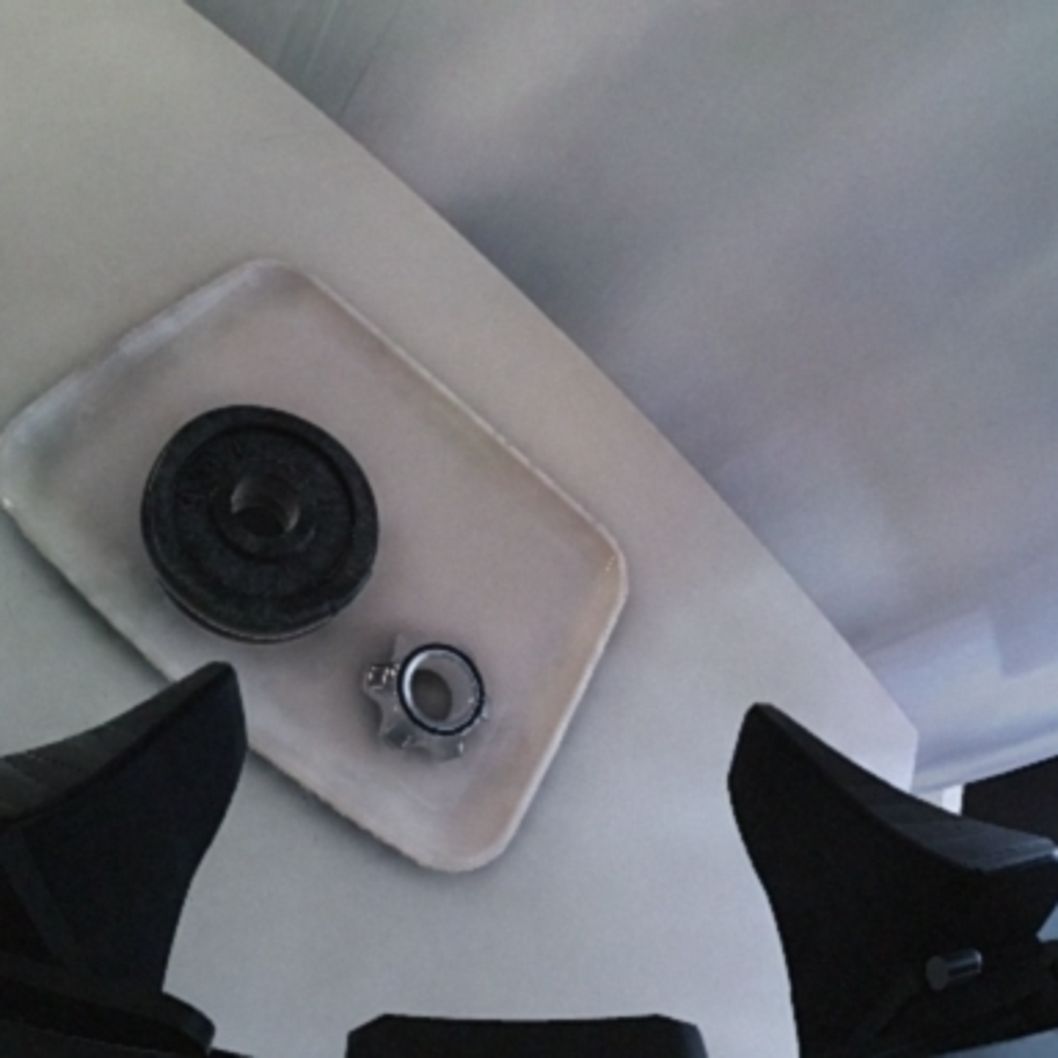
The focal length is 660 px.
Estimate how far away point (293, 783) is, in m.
0.220
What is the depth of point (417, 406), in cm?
32.2
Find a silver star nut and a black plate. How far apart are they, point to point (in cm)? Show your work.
Silver star nut: at (428, 654), depth: about 25.2 cm
Black plate: at (290, 447), depth: about 24.5 cm
Offset across the image: about 9.8 cm
Depth offset = 25.2 - 24.5 = 0.7 cm
Distance = sqrt(offset across the image^2 + depth offset^2) = sqrt(9.8^2 + 0.7^2) = 9.8 cm
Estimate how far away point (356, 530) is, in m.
0.242
